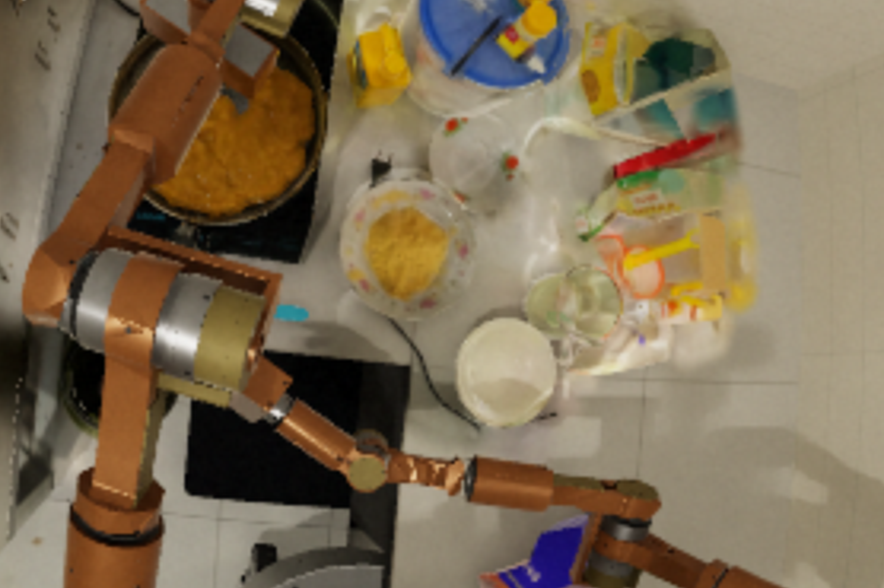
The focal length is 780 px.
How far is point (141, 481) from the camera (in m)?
0.441
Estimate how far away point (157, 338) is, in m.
0.413
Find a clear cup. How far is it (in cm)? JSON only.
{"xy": [573, 297], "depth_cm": 119.8}
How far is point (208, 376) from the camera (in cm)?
42.1
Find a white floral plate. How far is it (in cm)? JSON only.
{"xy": [373, 198], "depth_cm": 111.2}
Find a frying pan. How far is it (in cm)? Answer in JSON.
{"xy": [300, 71], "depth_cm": 97.5}
